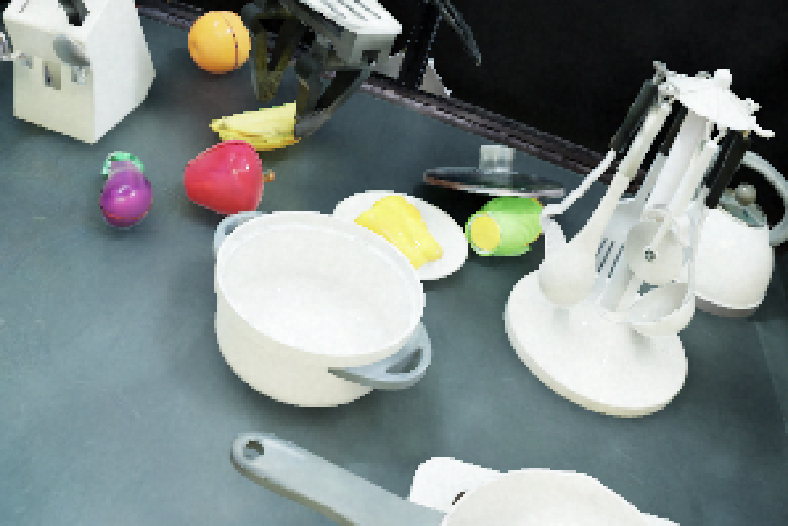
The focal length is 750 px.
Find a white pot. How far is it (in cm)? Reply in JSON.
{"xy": [294, 270], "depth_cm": 47.0}
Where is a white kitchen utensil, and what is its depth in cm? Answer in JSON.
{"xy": [651, 260], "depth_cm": 43.2}
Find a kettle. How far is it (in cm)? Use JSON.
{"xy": [747, 260], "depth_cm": 56.6}
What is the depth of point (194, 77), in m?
0.67
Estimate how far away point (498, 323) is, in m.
0.50
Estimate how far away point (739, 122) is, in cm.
39.8
